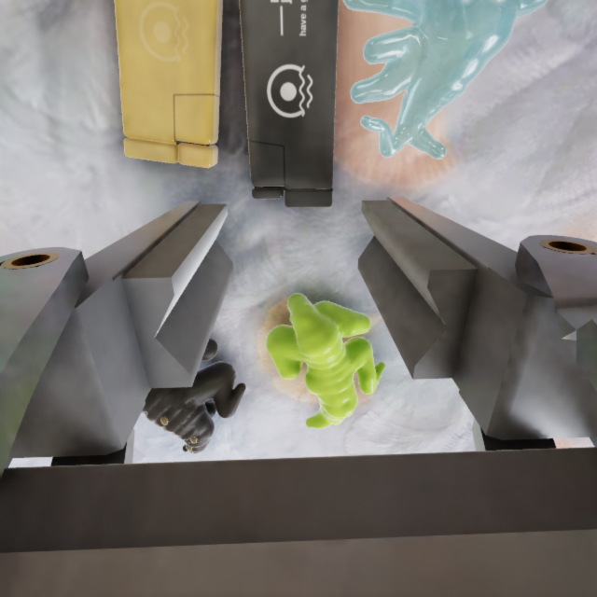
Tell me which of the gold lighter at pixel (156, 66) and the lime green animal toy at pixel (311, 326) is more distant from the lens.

The lime green animal toy

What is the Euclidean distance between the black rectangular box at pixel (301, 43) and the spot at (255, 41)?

Approximately 11 millimeters

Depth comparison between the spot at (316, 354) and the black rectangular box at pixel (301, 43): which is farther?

The spot at (316, 354)

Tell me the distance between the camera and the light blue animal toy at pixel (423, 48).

Approximately 85 millimeters

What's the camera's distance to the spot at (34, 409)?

Approximately 48 millimeters

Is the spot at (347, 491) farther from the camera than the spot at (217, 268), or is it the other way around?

The spot at (217, 268)

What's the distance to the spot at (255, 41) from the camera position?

Approximately 87 millimeters

